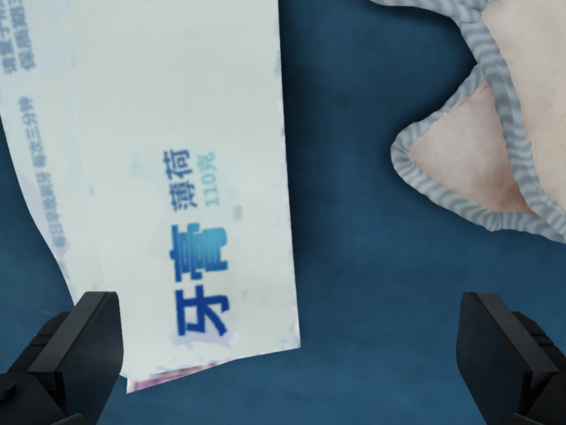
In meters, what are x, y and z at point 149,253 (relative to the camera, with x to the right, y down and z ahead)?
(-0.043, 0.013, 0.183)

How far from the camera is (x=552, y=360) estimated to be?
0.381 feet

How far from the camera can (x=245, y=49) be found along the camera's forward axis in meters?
0.168

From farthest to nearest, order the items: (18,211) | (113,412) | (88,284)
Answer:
(113,412)
(18,211)
(88,284)

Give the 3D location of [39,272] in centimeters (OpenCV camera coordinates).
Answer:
(-9.4, 2.3, 21.9)

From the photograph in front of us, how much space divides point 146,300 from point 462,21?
132 millimetres

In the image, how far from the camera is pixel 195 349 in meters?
0.195

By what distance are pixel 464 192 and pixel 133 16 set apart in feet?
0.405

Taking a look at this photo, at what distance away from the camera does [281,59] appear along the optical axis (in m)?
0.195

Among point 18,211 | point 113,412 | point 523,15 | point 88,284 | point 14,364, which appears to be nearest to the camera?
point 14,364

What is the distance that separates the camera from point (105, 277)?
184 millimetres

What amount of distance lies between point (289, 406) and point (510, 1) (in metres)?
0.172

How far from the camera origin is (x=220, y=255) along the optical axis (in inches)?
7.28

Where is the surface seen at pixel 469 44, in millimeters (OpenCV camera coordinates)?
(56, -50, 172)

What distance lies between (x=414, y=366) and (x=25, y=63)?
180mm

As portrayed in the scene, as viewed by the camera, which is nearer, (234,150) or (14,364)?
(14,364)

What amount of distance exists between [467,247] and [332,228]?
52 mm

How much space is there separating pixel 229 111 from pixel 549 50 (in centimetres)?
9.3

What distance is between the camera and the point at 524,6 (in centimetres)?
16.3

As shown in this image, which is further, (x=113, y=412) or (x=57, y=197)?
(x=113, y=412)

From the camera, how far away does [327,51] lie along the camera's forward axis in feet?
0.637

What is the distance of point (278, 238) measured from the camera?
0.605 ft

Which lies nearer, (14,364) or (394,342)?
(14,364)
